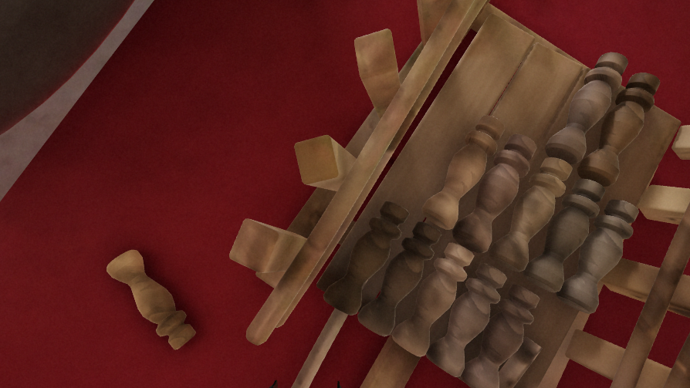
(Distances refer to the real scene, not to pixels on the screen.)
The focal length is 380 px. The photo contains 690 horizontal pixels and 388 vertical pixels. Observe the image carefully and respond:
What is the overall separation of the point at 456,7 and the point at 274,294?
6.38 inches

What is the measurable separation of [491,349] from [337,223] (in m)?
0.128

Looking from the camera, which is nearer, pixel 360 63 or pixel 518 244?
pixel 360 63

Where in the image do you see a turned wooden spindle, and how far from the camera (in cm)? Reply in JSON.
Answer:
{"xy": [608, 78], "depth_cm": 24.1}

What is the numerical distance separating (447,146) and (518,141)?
0.139ft

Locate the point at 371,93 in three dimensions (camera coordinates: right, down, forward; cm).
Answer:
(1.4, -5.1, 19.5)

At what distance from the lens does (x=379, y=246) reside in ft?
0.726

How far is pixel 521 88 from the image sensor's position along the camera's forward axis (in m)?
0.258

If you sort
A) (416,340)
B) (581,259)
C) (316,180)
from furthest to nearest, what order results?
(581,259) > (416,340) > (316,180)

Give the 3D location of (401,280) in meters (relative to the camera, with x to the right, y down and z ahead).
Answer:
(0.033, 0.050, 0.220)

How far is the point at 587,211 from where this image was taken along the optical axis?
233 millimetres

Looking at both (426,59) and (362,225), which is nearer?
(426,59)

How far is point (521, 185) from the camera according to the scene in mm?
251

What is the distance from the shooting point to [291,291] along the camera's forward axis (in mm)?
169

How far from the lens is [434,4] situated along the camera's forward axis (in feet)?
0.627

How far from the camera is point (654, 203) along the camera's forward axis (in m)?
0.250

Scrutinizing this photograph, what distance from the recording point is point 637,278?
0.771 feet

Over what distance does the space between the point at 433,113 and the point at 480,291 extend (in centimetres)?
11.7
